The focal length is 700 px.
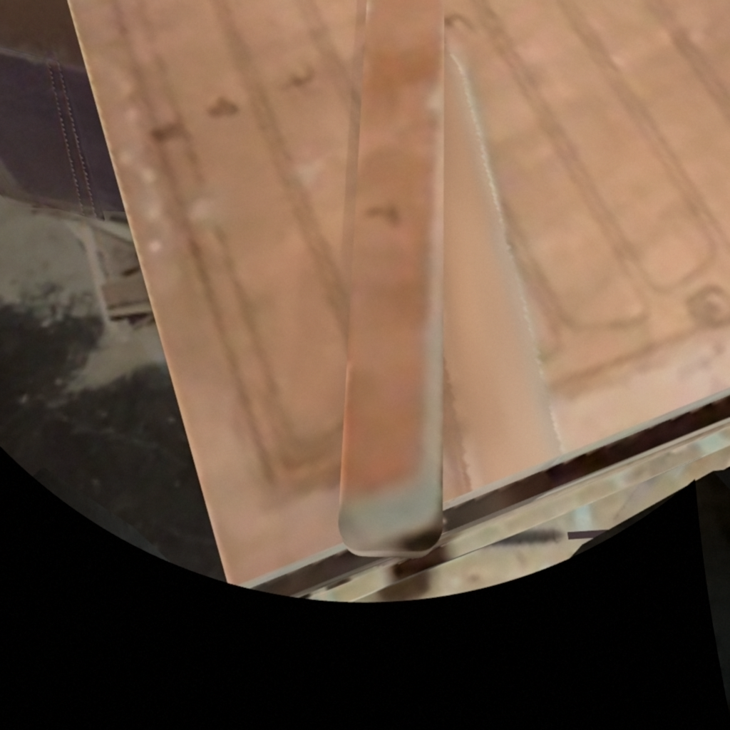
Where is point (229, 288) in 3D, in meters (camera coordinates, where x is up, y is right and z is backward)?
(0.019, -0.034, -0.176)

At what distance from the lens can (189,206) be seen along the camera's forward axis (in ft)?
0.61

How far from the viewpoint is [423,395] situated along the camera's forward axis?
0.492ft

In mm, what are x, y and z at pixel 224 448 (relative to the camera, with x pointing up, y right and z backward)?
(-19, -33, -162)

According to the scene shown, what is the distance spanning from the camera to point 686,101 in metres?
0.20

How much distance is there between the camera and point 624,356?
6.64 inches

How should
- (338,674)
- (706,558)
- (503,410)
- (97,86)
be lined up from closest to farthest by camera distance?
(338,674) < (706,558) < (503,410) < (97,86)

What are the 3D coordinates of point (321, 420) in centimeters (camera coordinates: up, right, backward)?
(-1.3, -1.0, -16.4)

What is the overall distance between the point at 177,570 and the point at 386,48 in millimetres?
190

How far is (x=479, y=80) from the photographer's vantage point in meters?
0.20

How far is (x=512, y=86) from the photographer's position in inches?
7.80

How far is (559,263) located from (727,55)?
8.7 centimetres

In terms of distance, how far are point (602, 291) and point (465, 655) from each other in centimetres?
16.9

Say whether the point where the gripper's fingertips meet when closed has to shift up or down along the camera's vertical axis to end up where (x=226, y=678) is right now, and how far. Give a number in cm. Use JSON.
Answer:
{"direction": "up", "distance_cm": 2.3}

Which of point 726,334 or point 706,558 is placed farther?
point 726,334

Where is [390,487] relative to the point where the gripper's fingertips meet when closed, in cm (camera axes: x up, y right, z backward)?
(0.6, 0.6, -3.6)

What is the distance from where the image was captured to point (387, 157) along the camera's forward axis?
172 millimetres

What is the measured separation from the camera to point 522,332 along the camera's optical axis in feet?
0.56

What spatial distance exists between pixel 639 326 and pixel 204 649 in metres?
0.17

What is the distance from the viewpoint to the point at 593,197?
18.5cm

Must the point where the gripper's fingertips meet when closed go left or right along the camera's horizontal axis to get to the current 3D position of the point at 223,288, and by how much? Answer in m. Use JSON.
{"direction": "left", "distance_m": 0.035}

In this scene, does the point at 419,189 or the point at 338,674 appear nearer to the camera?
the point at 338,674

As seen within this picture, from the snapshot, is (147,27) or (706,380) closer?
(706,380)

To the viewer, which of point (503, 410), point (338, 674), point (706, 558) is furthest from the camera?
point (503, 410)

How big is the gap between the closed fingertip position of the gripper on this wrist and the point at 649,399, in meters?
0.09

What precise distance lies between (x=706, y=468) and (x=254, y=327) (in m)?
0.22
